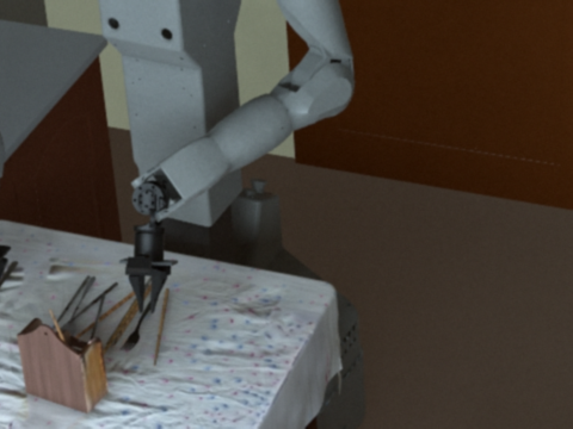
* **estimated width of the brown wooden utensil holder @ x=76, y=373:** 0.6 feet
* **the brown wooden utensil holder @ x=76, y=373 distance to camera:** 13.3 feet
